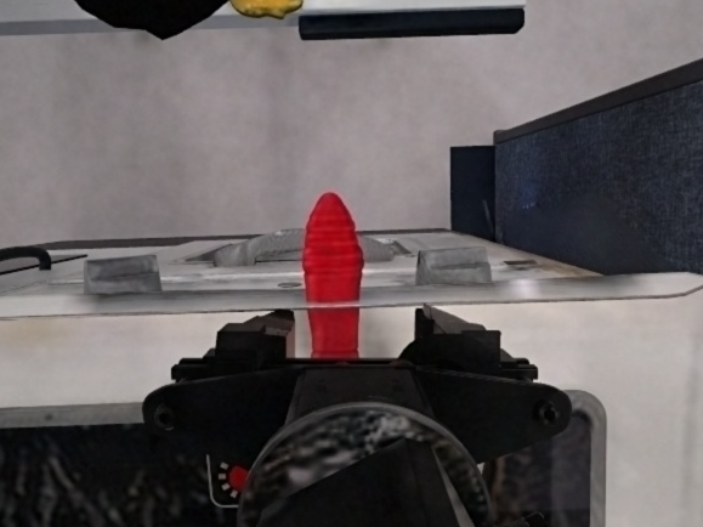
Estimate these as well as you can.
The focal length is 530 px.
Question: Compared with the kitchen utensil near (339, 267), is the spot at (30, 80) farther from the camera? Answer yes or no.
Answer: Yes

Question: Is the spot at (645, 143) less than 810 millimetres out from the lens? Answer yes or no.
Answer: Yes

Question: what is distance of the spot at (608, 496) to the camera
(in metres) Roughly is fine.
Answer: 0.24

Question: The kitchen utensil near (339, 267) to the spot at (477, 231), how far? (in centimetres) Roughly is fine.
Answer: 74

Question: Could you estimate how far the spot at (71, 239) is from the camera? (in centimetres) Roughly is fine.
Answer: 90

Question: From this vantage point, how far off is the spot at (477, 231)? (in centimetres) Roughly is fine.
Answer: 91

